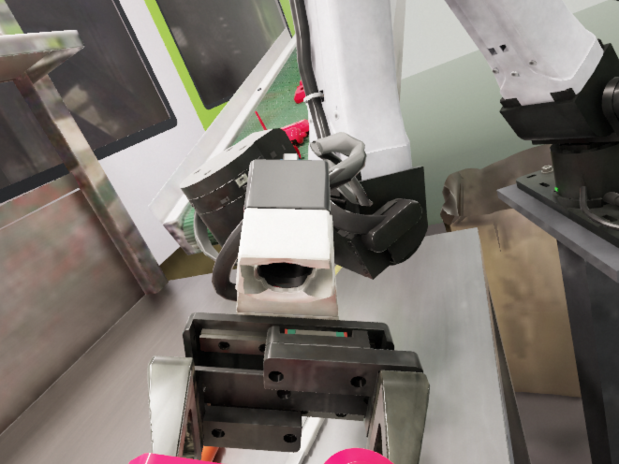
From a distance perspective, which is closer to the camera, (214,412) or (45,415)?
(214,412)

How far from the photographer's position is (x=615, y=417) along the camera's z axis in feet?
1.72

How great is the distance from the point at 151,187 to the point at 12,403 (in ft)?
1.61

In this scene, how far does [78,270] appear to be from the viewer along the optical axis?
59.0 centimetres

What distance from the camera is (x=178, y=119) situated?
37.60 inches

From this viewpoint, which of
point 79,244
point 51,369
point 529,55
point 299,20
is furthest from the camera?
point 79,244

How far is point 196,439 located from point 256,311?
0.06m

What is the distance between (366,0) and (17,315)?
0.58m

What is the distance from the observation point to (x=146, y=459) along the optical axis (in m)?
0.08

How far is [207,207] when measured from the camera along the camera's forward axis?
0.22m

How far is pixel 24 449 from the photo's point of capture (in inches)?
16.08

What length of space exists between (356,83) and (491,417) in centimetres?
24.4

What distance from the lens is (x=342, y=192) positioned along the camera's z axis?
25.0cm

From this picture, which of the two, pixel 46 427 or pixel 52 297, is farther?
pixel 52 297

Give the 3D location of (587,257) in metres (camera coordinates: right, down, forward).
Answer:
(0.247, 0.024, 0.381)

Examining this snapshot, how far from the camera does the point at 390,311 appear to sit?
1.374 feet

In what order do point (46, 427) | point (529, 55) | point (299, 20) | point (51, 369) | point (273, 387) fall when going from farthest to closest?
point (51, 369) → point (46, 427) → point (529, 55) → point (299, 20) → point (273, 387)

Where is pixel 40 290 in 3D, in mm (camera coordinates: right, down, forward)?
(-409, 89, 529)

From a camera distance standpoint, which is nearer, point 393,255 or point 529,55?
point 393,255

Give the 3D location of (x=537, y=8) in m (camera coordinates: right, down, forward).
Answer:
(0.170, -0.170, 0.319)

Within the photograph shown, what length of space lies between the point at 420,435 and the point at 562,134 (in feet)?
1.15

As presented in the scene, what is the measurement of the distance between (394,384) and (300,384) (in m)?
0.04

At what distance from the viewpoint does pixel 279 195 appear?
13.2cm
